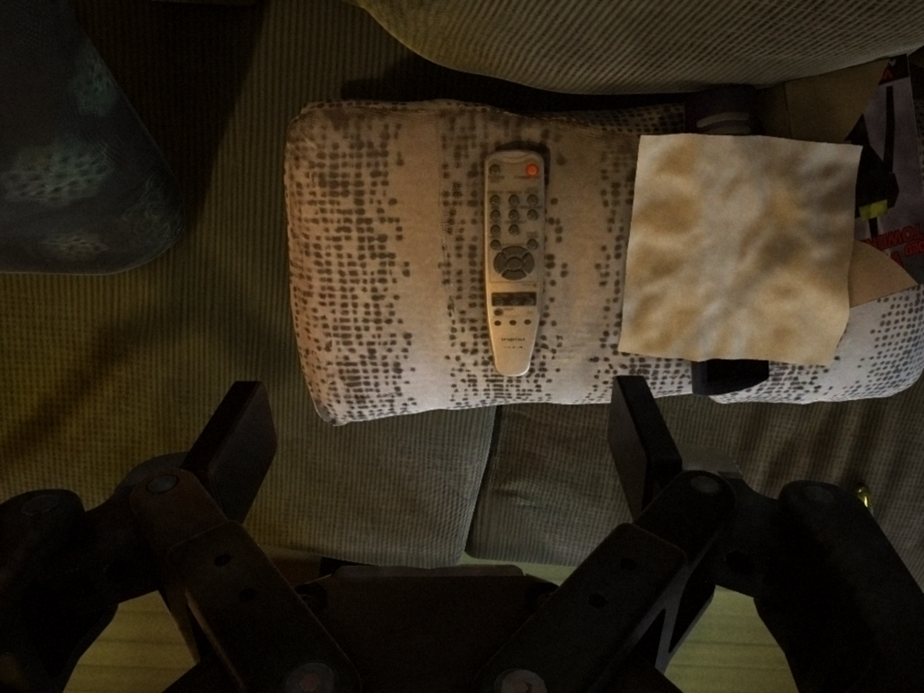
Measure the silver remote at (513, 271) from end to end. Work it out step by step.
Physical size ≈ 17.0 cm
Edges: (513, 149), (513, 376)
Size in the image = 376 - 149 = 227 px
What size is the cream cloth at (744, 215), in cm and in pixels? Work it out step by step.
Physical size ≈ 16.4 cm
Edges: (730, 358), (752, 136)
Size in the image = √((752 - 730)² + (358 - 136)²) = 223 px
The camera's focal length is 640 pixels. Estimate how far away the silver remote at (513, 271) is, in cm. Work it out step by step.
Distance from the camera = focal length × physical size / size in the image = 640 × 17.0 / 227 = 47.9 cm
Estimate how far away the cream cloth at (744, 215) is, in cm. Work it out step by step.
Distance from the camera = focal length × physical size / size in the image = 640 × 16.4 / 223 = 47.1 cm
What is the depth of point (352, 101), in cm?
47.4
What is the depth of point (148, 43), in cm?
56.4
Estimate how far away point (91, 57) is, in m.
0.41
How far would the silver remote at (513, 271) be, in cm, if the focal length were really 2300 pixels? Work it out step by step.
Distance from the camera = focal length × physical size / size in the image = 2300 × 17.0 / 227 = 172.2 cm
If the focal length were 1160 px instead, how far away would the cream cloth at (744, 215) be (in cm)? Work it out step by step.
Distance from the camera = focal length × physical size / size in the image = 1160 × 16.4 / 223 = 85.3 cm
